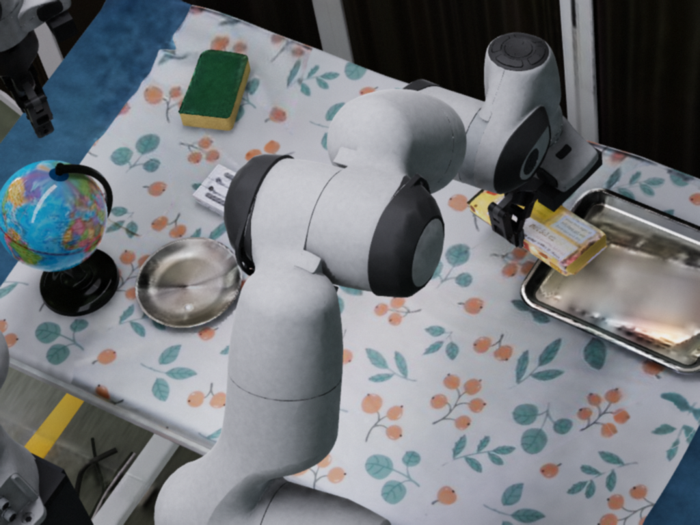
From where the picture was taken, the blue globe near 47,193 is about 2.3 m away.
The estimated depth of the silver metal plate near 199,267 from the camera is 2.5 m.
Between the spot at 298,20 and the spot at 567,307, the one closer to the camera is the spot at 567,307.
